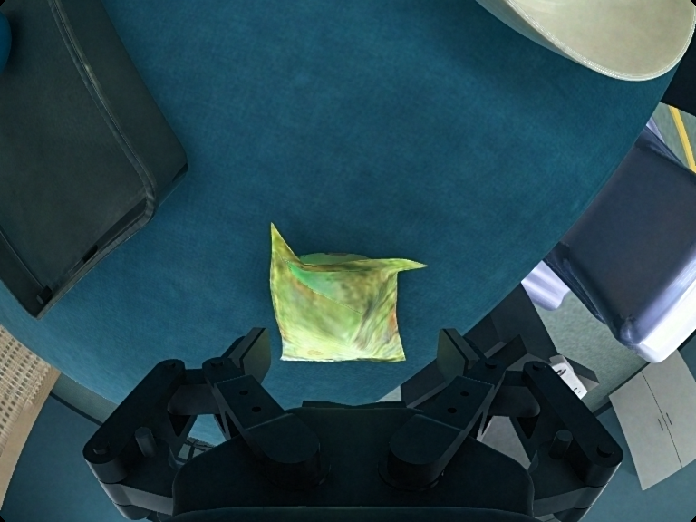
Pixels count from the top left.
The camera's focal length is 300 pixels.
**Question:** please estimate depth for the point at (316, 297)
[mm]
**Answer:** 139 mm

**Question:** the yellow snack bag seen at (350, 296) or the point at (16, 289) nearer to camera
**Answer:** the yellow snack bag seen at (350, 296)

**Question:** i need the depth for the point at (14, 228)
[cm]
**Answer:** 15 cm

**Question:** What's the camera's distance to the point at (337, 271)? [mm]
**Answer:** 150 mm

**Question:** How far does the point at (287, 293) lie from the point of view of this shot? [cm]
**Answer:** 15 cm

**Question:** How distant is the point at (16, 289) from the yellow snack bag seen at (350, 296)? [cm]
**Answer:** 34 cm

